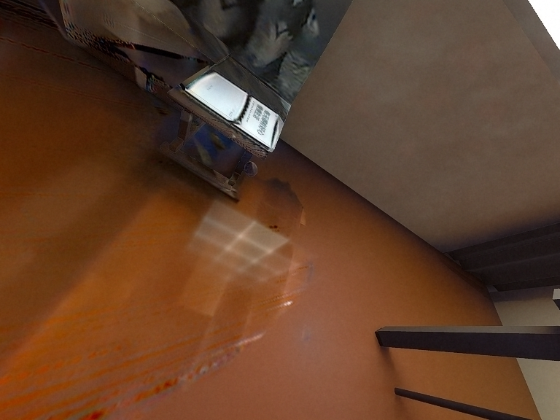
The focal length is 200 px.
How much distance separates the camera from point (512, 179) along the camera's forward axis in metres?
0.963

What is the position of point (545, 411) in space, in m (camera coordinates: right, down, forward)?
(1.541, 1.172, 1.159)

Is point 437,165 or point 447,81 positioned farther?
point 437,165

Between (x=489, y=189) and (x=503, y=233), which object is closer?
(x=489, y=189)

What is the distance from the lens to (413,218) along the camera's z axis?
4.275ft

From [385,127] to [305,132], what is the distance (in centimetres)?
37.1

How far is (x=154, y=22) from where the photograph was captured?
0.605 meters

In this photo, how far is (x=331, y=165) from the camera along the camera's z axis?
1.151m

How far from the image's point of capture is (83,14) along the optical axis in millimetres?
634

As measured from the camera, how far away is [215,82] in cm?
60.6

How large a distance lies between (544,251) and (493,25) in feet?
4.146

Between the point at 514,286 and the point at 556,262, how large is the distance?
1.095 feet

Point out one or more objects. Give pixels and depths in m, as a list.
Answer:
- flat white rectangle (251,98): 0.667 m

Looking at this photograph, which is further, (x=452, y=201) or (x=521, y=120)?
(x=452, y=201)

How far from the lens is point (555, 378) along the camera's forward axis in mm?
1181

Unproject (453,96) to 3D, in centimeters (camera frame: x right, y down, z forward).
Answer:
(67.7, -44.3, 77.9)

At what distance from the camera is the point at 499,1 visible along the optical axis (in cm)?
58.6

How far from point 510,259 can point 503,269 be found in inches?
7.77
